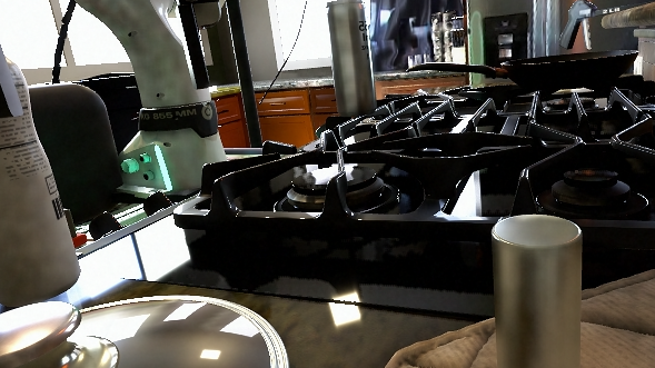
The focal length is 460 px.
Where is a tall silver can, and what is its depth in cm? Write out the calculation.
Position in the image: (354, 90)
Edges: (331, 60), (371, 55)
Apparent size = √((371 − 331)² + (60 − 55)²) = 40 px
Physical size ≈ 5.5 cm
Distance = focal length × physical size / apparent size = 460 × 5.5 / 40 = 63.2 cm
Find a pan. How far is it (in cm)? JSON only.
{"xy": [541, 68], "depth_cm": 67.3}
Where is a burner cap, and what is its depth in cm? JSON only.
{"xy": [593, 178], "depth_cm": 35.4}
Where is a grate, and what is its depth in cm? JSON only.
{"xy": [434, 222], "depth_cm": 30.4}
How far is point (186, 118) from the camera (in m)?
0.741
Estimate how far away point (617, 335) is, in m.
0.194
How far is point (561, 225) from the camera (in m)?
0.132
